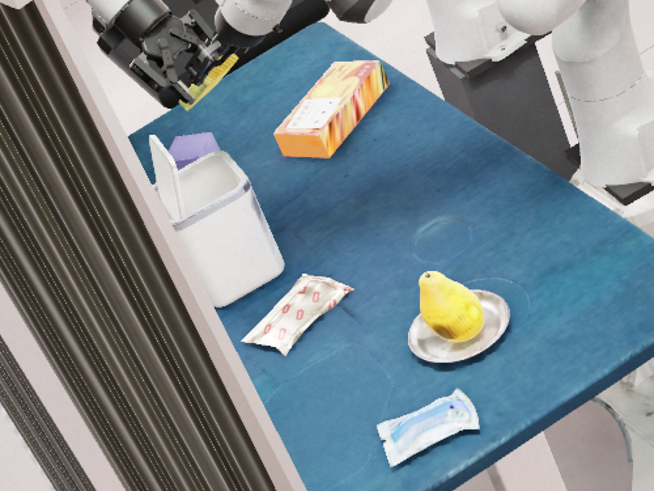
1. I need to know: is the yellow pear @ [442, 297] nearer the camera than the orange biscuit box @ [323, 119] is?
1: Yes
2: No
1
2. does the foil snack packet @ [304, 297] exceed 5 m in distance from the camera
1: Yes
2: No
2
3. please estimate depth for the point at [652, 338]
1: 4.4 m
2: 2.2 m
2
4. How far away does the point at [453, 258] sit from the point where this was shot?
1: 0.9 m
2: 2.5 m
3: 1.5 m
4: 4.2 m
2
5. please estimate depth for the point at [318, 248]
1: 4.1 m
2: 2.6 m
2
